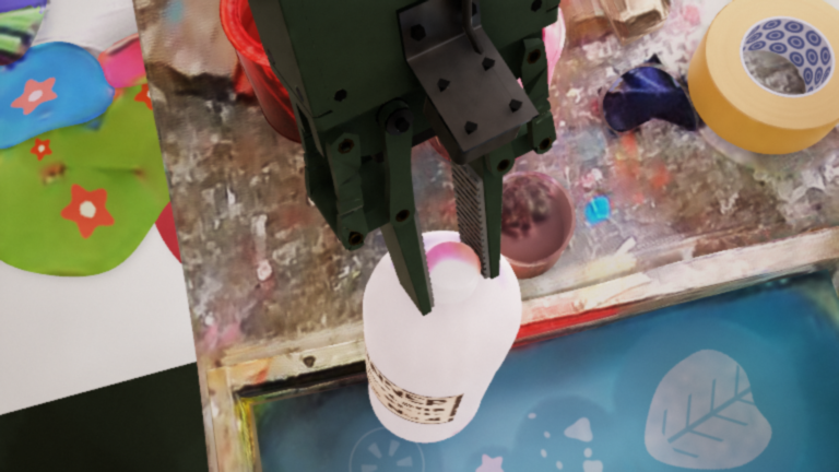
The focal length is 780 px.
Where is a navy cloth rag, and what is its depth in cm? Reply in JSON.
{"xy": [630, 95], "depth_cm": 70.7}
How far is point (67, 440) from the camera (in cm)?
92.9
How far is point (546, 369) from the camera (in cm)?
63.6
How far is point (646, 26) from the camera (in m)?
0.719
